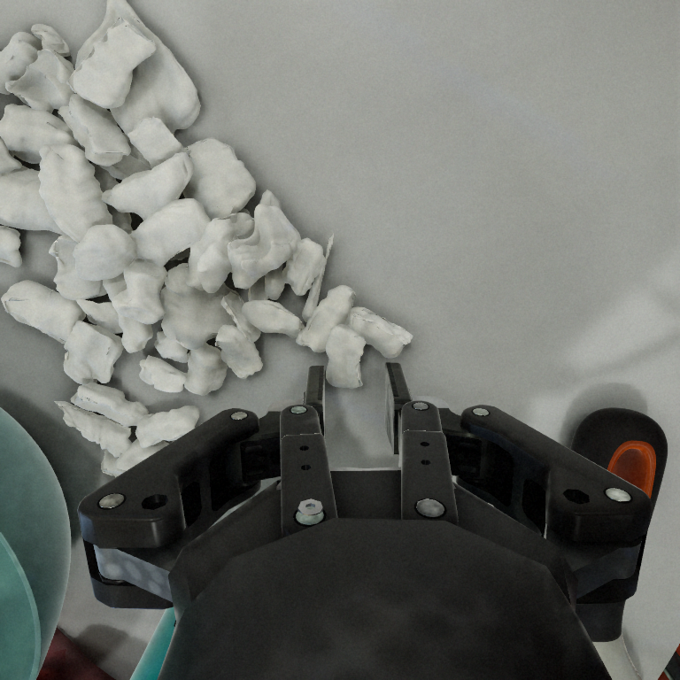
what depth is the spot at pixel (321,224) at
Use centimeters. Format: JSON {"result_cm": 20.0}
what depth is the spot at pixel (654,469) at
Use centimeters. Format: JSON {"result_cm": 20.6}
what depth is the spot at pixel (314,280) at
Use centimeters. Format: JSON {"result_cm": 20.0}
